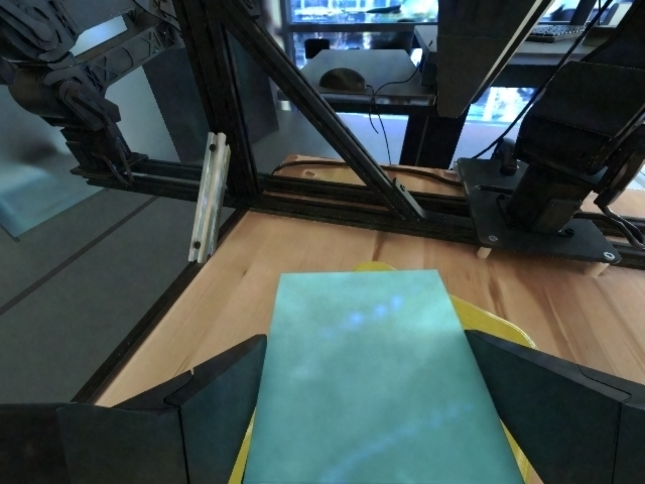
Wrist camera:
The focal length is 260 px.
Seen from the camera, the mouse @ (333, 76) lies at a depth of 58.2 centimeters.
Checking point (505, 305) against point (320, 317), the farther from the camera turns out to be point (505, 305).
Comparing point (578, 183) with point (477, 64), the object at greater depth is point (578, 183).
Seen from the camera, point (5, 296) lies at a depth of 125.9 centimeters.
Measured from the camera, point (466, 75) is 11.7 centimeters away.
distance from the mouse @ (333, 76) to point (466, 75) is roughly 55.5 centimeters
